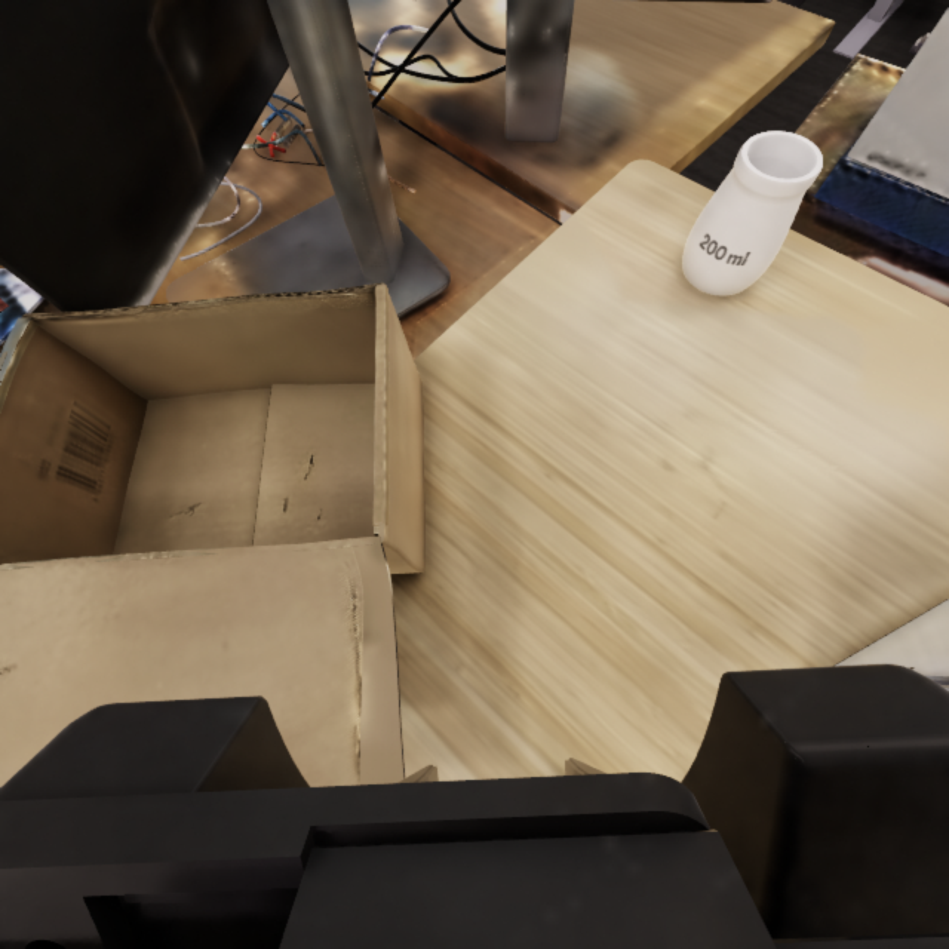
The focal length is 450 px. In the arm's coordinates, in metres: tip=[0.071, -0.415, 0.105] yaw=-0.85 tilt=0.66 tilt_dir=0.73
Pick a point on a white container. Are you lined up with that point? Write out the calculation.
White container: pixel (782, 162)
Where the gripper would land if lowered straight down: (500, 711)
Gap right in the picture ≈ 0.231 m
Gap up in the picture ≈ 0.355 m
Picture right, in the arm's axes = (cos(yaw), sin(yaw)) = (cos(-0.85), sin(-0.85)) = (0.660, -0.751)
Picture up, in the arm's axes = (-sin(yaw), cos(yaw)) = (0.751, 0.660)
Move = gap right × picture right + gap up × picture up = 0.231 × (0.660, -0.751) + 0.355 × (0.751, 0.660) = (0.419, 0.061) m
Target = tip + move = (0.071, -0.415) + (0.419, 0.061) = (0.490, -0.354) m
Length of the move = √(0.419² + 0.061²) = 0.423 m
Lined up (within 0.02 m)? 0.423 ≥ 0.02, so no
